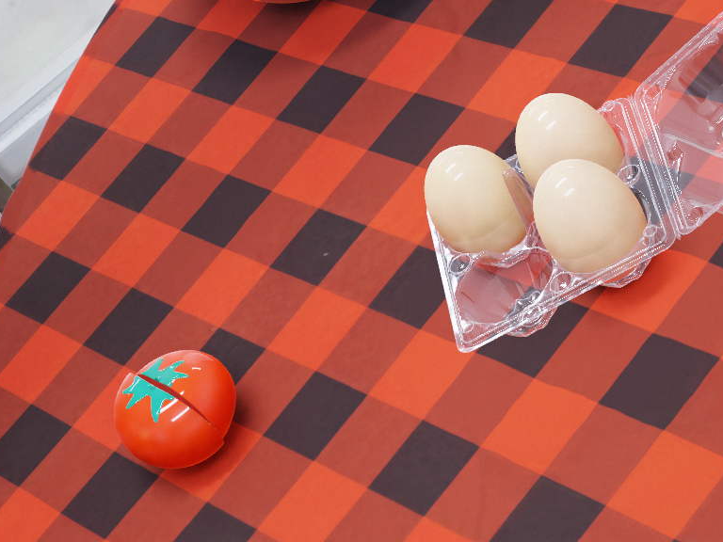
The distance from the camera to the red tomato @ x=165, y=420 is 114.6 cm.
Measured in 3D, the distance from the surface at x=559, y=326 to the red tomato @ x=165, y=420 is 18.8 cm.
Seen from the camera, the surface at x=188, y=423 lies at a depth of 114.5 cm.
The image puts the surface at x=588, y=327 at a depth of 109.7 cm.
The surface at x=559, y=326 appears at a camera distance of 110.7 cm.
